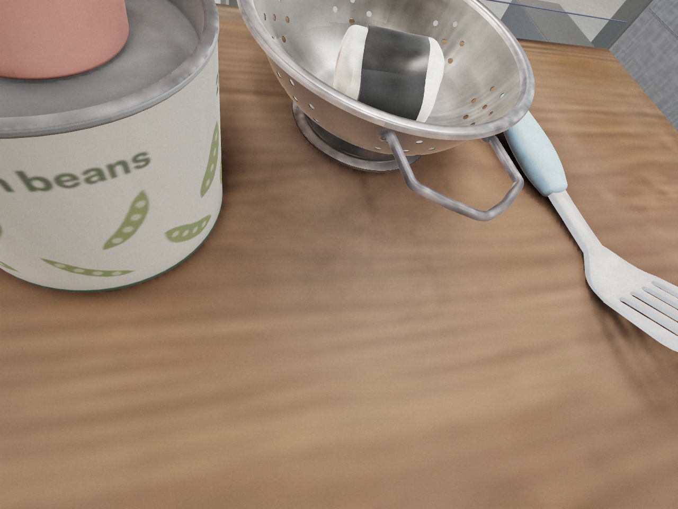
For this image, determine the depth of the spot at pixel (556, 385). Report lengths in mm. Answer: 113
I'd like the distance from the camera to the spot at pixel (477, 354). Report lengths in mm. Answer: 112
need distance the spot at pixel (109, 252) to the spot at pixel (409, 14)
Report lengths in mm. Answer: 145
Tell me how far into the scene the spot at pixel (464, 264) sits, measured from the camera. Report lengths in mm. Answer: 128
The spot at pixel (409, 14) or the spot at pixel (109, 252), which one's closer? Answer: spot at pixel (109, 252)
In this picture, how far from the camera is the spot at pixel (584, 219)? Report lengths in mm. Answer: 148
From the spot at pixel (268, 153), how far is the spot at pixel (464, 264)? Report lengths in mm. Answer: 78
